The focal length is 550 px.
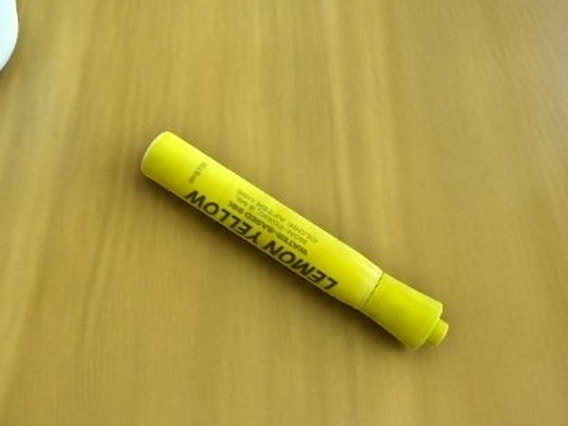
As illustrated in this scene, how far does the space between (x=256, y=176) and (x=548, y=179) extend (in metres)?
0.126

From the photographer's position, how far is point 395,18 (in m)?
0.269

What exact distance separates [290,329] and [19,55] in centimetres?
15.7

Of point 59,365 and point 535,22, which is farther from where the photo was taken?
point 535,22

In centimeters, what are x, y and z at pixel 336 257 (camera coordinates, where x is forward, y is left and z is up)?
(18.6, -1.8, -1.5)

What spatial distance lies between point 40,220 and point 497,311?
0.170 m

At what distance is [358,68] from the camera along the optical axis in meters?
0.251

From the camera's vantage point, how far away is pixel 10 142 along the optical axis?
0.677 ft

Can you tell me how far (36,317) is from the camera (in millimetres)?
179

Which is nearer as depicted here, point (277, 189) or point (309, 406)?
point (309, 406)

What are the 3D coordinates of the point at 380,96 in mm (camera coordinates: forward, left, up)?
(246, -42, 52)

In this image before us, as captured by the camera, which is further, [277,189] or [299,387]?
[277,189]

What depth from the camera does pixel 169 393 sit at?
17.6 cm

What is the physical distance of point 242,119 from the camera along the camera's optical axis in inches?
8.99

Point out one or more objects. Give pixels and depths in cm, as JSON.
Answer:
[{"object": "yellow marker", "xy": [245, 210], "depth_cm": 19.0}]

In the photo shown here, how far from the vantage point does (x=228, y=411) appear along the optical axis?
0.579ft

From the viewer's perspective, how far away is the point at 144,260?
0.637 feet

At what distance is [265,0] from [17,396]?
0.647 ft
